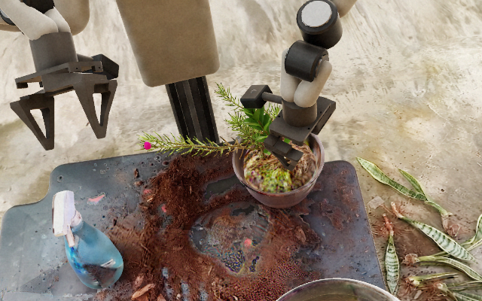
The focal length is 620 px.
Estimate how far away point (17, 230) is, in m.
1.25
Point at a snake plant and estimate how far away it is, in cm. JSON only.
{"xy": [442, 287], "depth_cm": 179.2}
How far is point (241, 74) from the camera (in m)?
2.44
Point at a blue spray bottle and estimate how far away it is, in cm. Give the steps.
Position in the image: (86, 253)
Edges: (73, 270), (112, 242)
Span in pixels = sqrt((112 - 73)^2 + (270 - 242)^2) = 48 px
Actual span: about 8.1 cm
Depth = focal length * actual span / span in pixels = 620 * 8.1 / 48 = 104.6 cm
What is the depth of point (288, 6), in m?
2.64
